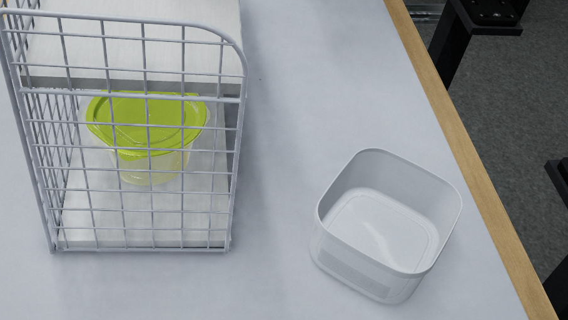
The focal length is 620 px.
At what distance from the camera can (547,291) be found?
74.5 centimetres

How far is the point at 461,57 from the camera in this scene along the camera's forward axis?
3.363 ft

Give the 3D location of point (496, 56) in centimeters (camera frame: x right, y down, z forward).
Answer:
(66.7, -32.6, 194.7)

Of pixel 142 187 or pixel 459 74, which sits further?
pixel 459 74

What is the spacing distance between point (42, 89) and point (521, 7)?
195.1 centimetres

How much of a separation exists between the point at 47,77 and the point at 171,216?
0.663 ft

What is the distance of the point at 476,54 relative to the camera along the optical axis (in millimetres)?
1939

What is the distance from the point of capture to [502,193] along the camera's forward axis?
1551mm

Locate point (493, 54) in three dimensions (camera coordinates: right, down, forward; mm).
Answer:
(658, -331, 1949)

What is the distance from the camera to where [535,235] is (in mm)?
1474

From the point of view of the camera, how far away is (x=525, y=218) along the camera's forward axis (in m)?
1.50

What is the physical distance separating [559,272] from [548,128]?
1130 millimetres

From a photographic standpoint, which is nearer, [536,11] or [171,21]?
[171,21]

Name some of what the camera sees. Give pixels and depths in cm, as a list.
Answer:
- translucent box (357, 223): 60.8 cm
- white wire rack (123, 51): 42.5 cm

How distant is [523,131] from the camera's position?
5.643 feet

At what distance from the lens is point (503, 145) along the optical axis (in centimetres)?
167.1

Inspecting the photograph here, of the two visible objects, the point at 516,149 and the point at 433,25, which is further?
the point at 433,25

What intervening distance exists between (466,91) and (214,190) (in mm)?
1371
